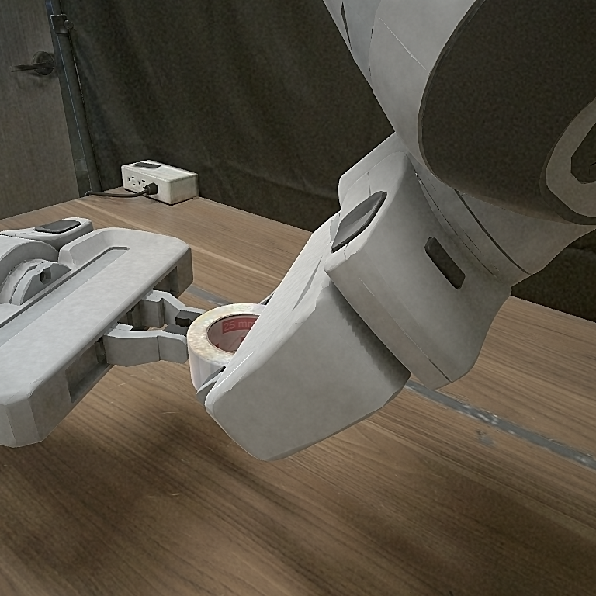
- Report the depth value at the white box seen at (174, 181).
(A) 973 millimetres
(B) 92 millimetres
(C) 202 millimetres
(D) 443 millimetres
- (A) 973 millimetres
- How far away does the point at (3, 497) sit from the point where this was shot?
(A) 417 millimetres
(B) 92 millimetres
(C) 195 millimetres
(D) 43 millimetres
- (A) 417 millimetres
- Depth reading at the point at (278, 527)?
(A) 402 millimetres
(B) 765 millimetres
- (A) 402 millimetres
